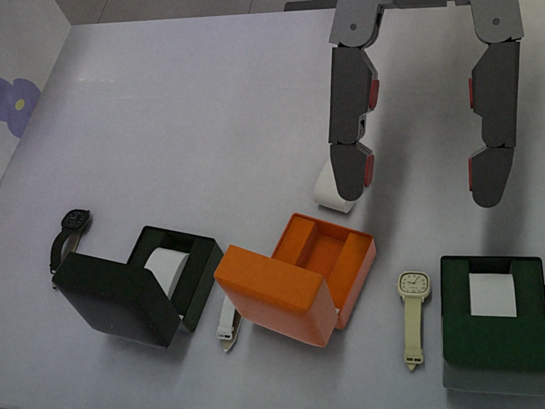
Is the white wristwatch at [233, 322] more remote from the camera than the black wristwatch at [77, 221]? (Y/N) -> N.
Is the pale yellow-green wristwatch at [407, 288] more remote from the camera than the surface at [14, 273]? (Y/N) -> N.
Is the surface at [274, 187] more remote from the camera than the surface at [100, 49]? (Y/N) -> N.
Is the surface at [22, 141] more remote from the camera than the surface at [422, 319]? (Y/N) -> Y.
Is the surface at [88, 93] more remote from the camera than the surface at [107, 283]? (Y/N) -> Y.
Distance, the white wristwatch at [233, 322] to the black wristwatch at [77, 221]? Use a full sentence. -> The segment joining the white wristwatch at [233, 322] and the black wristwatch at [77, 221] has a length of 26.4 cm.
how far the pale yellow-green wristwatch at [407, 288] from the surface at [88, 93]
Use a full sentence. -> The distance of the pale yellow-green wristwatch at [407, 288] from the surface at [88, 93] is about 60.0 cm.
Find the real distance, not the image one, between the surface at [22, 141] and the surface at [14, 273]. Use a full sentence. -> The segment joining the surface at [22, 141] and the surface at [14, 273] has a length of 23.6 cm.
